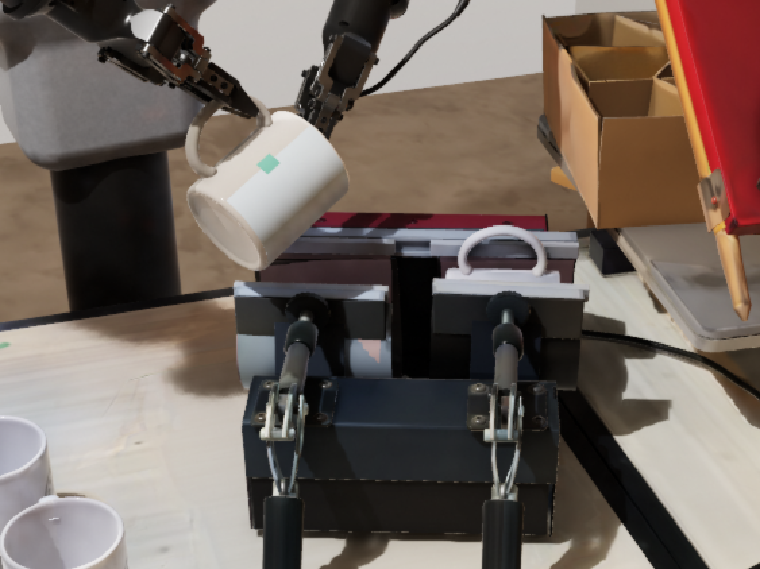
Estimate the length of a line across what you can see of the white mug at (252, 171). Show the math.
Real size ~ 11.9 cm
Edge pixels: (197, 223), (306, 121)
Size in pixels = sqrt((306 - 197)**2 + (223 - 121)**2) = 149 px
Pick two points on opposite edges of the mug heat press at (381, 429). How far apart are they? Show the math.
Real size ~ 23.7 cm
Edge pixels: (241, 429), (560, 429)
Size in pixels = 560 - 241 = 319 px
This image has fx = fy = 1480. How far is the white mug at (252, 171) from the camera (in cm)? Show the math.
Distance = focal length * real size / size in pixels = 1480 * 11.9 / 149 = 118.2 cm
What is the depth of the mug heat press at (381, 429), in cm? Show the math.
Distance = focal length * real size / size in pixels = 1480 * 23.7 / 319 = 110.0 cm
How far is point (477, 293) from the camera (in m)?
1.189
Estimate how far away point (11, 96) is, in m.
1.512
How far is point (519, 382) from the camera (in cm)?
115.3
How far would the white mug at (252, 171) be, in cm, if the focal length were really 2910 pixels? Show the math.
Distance = focal length * real size / size in pixels = 2910 * 11.9 / 149 = 232.4 cm
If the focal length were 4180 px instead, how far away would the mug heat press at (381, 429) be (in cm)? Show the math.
Distance = focal length * real size / size in pixels = 4180 * 23.7 / 319 = 310.6 cm
